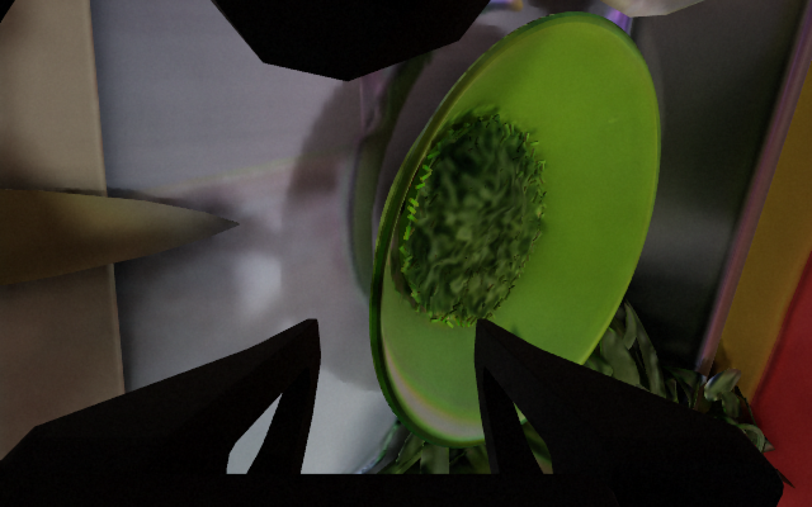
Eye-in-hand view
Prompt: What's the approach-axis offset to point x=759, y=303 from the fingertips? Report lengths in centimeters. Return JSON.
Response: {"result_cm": 15.1}

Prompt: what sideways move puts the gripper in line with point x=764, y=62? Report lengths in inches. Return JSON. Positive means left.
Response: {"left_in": -7.3}

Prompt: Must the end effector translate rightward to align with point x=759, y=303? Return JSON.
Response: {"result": true}

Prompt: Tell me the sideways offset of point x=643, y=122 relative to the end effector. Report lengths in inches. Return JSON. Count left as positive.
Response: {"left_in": -4.5}

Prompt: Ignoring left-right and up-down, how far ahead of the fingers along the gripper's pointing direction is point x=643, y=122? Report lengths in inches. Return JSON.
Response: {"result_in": 4.4}

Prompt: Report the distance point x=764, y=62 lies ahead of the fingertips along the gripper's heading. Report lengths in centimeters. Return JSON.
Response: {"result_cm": 14.2}

